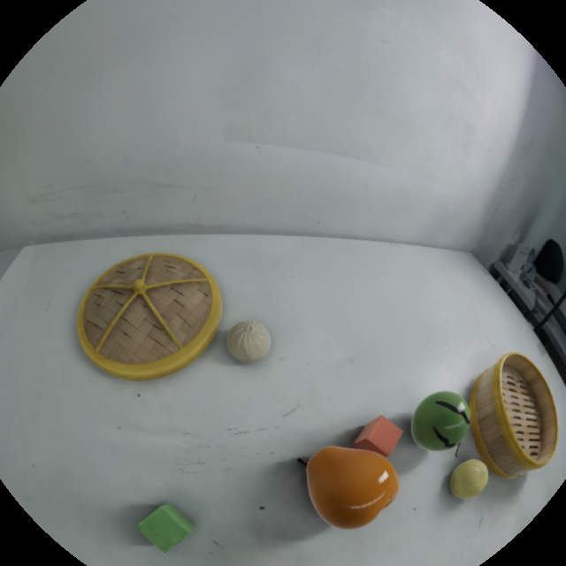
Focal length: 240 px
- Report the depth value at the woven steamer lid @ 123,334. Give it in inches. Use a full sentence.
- From the viewpoint of this photo, the woven steamer lid @ 123,334 is 9.3 inches away.
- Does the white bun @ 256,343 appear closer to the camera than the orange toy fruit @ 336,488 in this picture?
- Nope.
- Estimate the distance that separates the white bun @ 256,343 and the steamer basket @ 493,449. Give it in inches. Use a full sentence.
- Taking depth into account, the white bun @ 256,343 and the steamer basket @ 493,449 are 14.7 inches apart.
